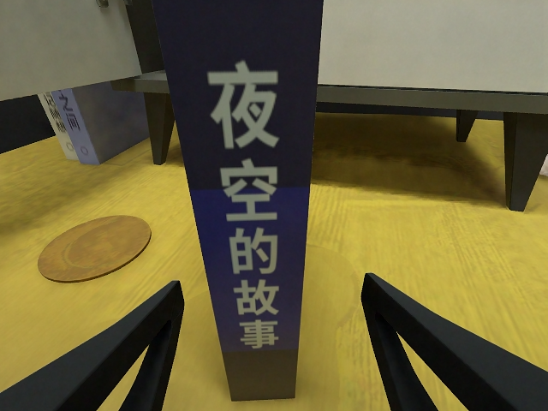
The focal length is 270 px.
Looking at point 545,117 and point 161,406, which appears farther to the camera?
point 545,117

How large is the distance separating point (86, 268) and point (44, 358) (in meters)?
0.081

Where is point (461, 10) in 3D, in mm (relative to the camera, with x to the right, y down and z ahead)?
(161, -168, 235)

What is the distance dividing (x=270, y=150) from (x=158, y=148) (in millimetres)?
407

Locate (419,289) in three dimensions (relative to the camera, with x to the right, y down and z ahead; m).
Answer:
(0.123, 0.071, 0.230)

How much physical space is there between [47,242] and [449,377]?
1.166ft

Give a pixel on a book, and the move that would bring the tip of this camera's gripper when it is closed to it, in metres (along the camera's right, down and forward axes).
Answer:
[251,85], offset (-0.005, -0.064, -0.042)

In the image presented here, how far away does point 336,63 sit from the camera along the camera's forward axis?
28.3cm

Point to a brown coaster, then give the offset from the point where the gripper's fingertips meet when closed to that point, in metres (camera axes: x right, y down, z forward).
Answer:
[114, 242], offset (-0.162, 0.004, 0.167)

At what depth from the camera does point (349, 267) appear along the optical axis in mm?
252

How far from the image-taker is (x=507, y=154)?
1.047 ft

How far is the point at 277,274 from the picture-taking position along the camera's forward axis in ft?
0.346

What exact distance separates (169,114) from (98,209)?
174 millimetres

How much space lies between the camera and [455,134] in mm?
569

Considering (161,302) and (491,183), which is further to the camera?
(491,183)

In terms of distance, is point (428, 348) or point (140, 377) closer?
point (428, 348)

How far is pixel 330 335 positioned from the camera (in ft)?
0.643

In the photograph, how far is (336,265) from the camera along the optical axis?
0.254m

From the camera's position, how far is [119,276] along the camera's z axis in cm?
24.5
